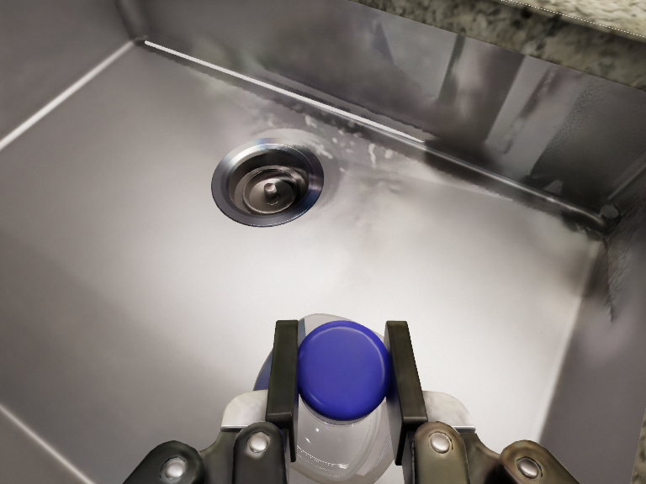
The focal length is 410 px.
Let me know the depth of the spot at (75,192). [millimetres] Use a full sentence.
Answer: The range from the camera to the spot at (75,192) is 416 mm.
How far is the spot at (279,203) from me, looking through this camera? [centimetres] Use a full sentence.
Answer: Seen from the camera, the spot at (279,203) lies at a depth of 44.3 cm.
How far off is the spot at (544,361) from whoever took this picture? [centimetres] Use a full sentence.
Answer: The spot at (544,361) sits 31.7 cm from the camera.
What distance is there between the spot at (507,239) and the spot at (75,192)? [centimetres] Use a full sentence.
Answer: From the spot at (507,239) to the spot at (75,192) it is 42.7 cm.
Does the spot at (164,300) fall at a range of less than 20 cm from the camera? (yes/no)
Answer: no
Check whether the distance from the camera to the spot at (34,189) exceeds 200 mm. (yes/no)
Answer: yes
